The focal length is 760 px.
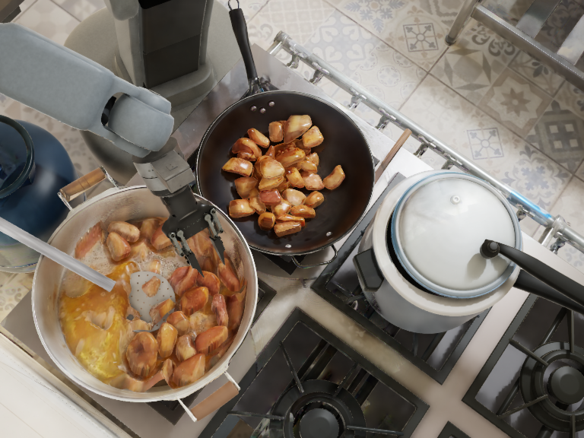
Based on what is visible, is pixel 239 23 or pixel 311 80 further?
pixel 311 80

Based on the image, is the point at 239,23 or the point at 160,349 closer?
the point at 160,349

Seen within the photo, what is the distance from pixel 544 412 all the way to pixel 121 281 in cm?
83.1

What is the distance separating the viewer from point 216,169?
1480 millimetres

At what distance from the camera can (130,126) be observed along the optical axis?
3.628 feet

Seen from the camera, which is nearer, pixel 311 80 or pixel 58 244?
pixel 58 244

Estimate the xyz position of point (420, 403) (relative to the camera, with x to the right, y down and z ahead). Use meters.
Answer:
(0.237, 0.339, 1.406)

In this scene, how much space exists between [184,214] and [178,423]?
403 millimetres

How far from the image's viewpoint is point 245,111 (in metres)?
1.488

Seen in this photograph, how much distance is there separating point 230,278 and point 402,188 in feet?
1.144

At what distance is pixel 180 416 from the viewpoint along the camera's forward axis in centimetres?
136.7

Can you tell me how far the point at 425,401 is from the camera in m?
1.420

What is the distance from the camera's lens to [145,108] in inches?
43.58

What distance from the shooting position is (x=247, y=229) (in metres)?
1.460

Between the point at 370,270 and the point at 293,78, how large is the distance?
0.523 meters

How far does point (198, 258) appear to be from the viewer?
1394 millimetres

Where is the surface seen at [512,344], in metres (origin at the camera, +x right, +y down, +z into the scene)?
(0.425, 0.240, 1.469)
